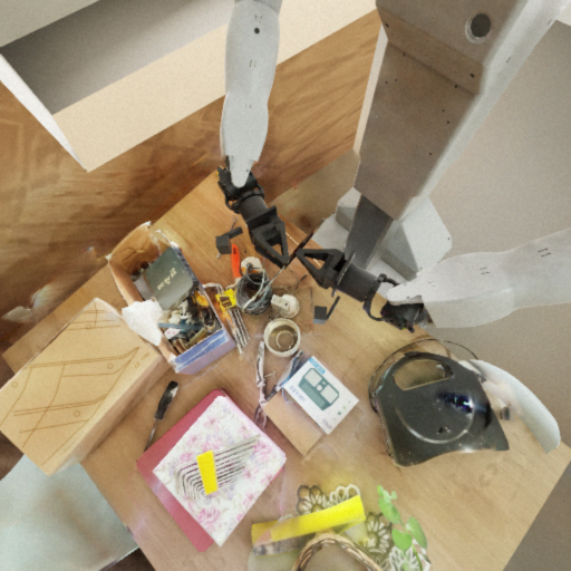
[INFO] the white lamp carton near (321, 398) depth estimate: 27.4 in
[INFO] viewer distance to the black sandwich maker near (464, 410): 26.0 in
[INFO] larger camera distance the brown cardboard box near (99, 374) or pixel (432, 61): the brown cardboard box near (99, 374)
[INFO] distance between the black sandwich maker near (464, 410) and the white lamp carton near (321, 398): 11.7 in
[INFO] depth to pixel (259, 287): 32.7 in
